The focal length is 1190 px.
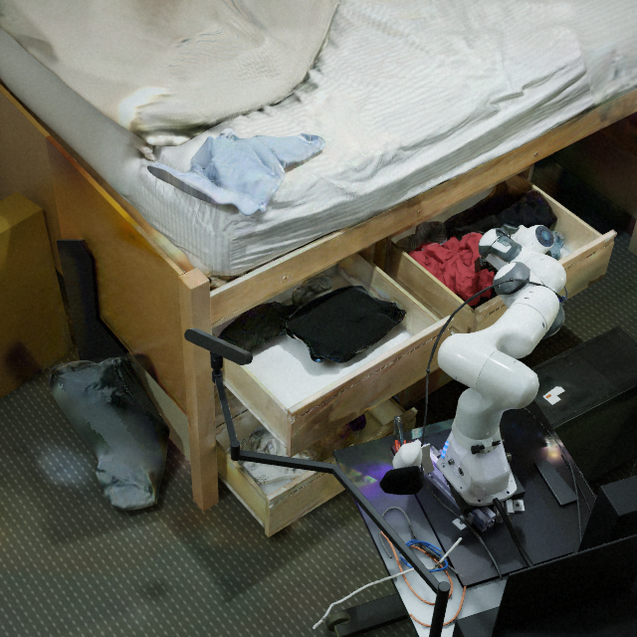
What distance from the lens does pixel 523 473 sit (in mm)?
3115

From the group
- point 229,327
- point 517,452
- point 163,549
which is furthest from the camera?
point 163,549

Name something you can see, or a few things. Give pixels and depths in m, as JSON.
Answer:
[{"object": "light blue shirt", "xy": [208, 175], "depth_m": 3.198}, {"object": "black angled panel", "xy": [90, 326], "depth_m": 4.002}, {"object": "black folded clothing", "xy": [351, 321], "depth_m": 3.662}, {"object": "grey bag", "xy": [99, 389], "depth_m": 3.969}, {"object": "crumpled grey-brown cloth", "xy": [308, 291], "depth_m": 3.695}]

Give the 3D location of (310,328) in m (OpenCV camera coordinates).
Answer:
(-0.026, 0.032, 3.635)

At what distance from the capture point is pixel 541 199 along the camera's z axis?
400.1cm

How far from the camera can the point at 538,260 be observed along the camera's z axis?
3.128m

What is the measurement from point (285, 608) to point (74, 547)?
0.708m

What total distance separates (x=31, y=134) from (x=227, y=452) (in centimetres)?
117.9

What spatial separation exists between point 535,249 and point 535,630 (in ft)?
3.818

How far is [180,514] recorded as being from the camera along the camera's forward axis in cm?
389.9

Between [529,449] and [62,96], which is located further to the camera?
[62,96]

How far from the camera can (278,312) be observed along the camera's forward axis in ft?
12.014

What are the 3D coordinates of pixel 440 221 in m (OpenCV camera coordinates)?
(0.419, -0.333, 4.084)

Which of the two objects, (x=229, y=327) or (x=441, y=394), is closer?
(x=229, y=327)

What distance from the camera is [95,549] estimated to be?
12.441 feet

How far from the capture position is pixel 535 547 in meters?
2.954

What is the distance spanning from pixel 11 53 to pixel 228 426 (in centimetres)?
173.0

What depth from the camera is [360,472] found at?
3.118 m
